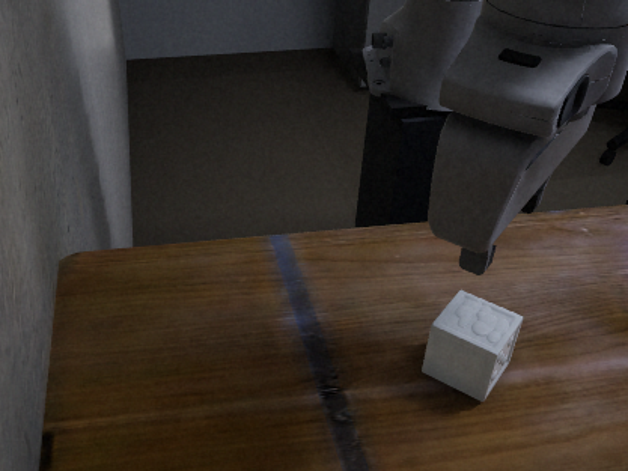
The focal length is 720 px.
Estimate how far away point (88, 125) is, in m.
1.155
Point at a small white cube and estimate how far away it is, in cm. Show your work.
Pixel: (481, 349)
Endpoints: (449, 384), (490, 302)
Span in pixels = sqrt((490 - 449)**2 + (384 - 302)**2) = 92 px
Real span ~ 7.4 cm
Depth = focal length * real span / span in pixels = 720 * 7.4 / 92 = 57.9 cm
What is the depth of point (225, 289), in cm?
67.8
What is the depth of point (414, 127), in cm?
95.8
